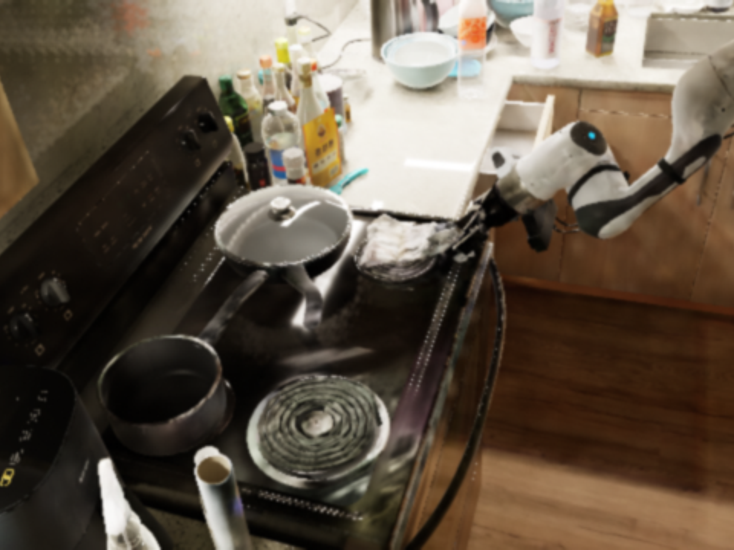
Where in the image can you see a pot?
(181, 387)

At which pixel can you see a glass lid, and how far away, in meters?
[291, 219], 1.525 meters

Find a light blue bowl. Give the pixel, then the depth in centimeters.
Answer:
[409,78], 216.8 centimeters

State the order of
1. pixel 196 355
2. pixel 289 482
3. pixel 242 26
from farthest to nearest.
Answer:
pixel 242 26
pixel 196 355
pixel 289 482

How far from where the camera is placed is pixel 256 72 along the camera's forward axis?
205.1cm

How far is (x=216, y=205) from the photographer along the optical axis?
1690mm

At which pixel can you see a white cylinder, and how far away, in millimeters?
(228, 538), 977 millimeters

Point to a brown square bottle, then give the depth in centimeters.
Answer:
(597, 46), 226.8 centimeters

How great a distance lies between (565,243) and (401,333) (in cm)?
134.1

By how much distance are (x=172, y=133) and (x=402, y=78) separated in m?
0.868

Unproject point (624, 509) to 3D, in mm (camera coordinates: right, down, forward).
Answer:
(678, 620, 2144)

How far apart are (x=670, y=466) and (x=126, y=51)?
1772mm

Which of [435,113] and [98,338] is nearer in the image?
[98,338]

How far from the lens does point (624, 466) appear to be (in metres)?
2.248

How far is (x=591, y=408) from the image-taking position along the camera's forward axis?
7.920 feet

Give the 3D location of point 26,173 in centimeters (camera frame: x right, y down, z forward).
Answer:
(-37.1, -11.1, 84.7)

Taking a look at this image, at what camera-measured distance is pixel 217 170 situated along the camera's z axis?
1.700 metres

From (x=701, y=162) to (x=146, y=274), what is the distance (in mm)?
974

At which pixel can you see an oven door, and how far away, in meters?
[471, 408], 1.725 meters

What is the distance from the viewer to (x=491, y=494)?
2201 millimetres

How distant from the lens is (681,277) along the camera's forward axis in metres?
2.554

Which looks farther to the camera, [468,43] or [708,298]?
[708,298]

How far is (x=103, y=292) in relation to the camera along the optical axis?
1310mm
